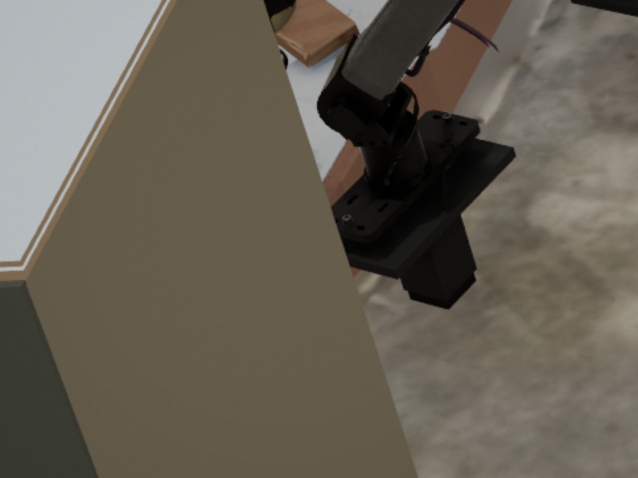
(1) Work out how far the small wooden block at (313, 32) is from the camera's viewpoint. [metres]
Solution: 4.37 meters
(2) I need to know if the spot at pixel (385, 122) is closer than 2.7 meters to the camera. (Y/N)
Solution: N
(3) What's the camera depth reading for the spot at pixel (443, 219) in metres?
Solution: 4.06 meters
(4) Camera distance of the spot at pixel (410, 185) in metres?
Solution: 4.06 meters
